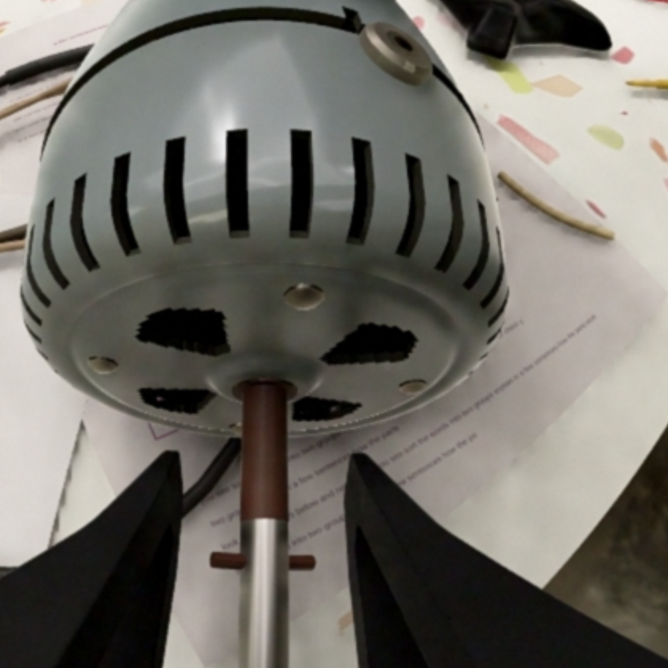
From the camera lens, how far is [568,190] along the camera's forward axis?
201 mm

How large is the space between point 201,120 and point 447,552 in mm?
66

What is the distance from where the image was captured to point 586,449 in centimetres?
15.4

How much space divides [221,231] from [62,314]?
3.3cm

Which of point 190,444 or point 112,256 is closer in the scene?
point 112,256

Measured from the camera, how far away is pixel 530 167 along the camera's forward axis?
0.203m

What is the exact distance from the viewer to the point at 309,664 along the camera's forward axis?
0.122 metres

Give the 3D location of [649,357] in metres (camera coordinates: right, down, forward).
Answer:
(0.111, 0.013, 0.170)

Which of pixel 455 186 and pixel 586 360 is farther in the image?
pixel 586 360

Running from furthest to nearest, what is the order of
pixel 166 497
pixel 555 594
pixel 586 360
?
pixel 555 594
pixel 586 360
pixel 166 497

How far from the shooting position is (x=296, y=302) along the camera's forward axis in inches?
2.92

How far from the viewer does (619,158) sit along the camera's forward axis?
214 millimetres

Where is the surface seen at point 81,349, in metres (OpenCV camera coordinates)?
(-0.043, 0.004, 0.087)

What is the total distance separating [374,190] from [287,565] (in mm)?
60

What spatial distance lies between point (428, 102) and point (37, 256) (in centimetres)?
6.6

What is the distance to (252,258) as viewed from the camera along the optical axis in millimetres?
67

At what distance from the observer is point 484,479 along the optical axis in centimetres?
14.7

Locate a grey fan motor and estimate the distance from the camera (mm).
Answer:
(191, 161), 63 mm
